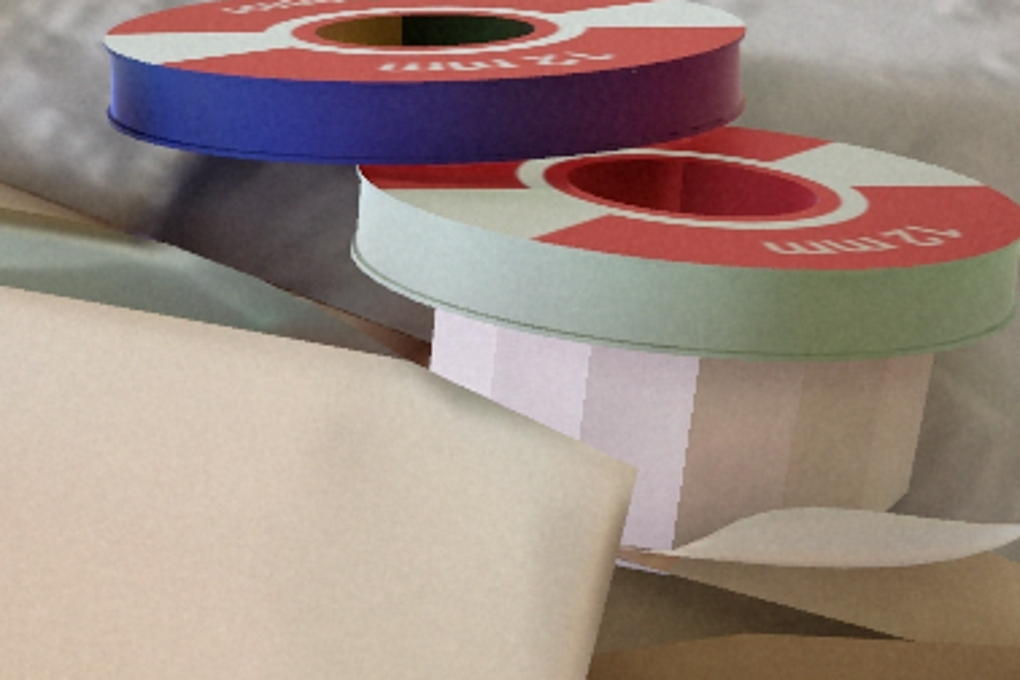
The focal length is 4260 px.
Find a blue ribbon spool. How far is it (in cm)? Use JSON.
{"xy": [524, 58], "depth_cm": 60.6}
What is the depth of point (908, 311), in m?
0.568
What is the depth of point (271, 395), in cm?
55.5
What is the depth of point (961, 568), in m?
0.598
